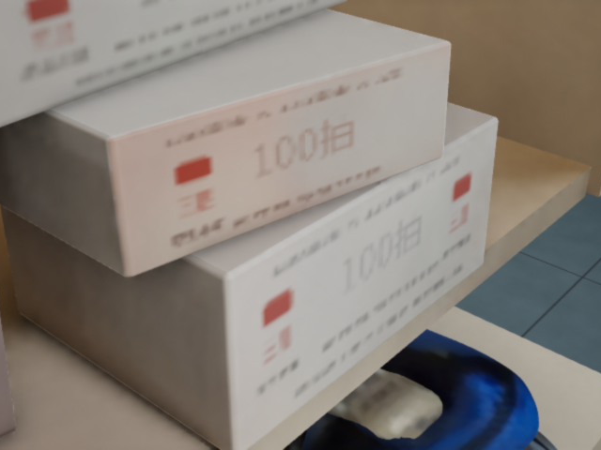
The depth at the tissue box at (85, 178) is 25.0 centimetres.
Looking through the camera, pixel (243, 375) is about 28.1 centimetres away.
From the lens, pixel (107, 45) is about 25.8 centimetres away.
Of pixel (452, 77) and pixel (78, 23), nearest the camera position is pixel (78, 23).
Comparing how far pixel (241, 322) and pixel (421, 442) are from the camera, the farther is pixel (421, 442).
The camera is separated from pixel (183, 22) by 28.0 centimetres.
